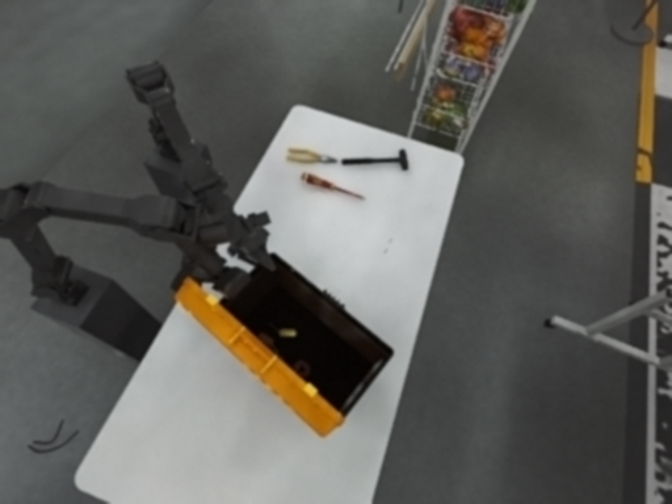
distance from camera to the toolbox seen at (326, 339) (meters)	0.98
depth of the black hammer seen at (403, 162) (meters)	1.23
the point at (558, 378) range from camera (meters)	1.72
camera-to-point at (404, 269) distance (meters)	1.09
